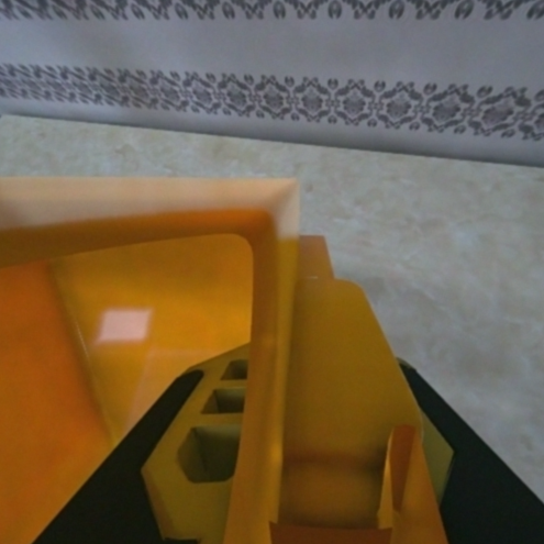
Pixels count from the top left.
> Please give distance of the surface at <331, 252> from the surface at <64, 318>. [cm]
28.0 centimeters
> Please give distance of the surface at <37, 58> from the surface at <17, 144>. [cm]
22.2 centimeters
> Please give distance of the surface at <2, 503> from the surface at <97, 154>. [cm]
54.0 centimeters
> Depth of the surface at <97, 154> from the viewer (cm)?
47.2 centimeters
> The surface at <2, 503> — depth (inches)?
4.1 inches
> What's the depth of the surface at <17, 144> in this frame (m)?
0.529 meters
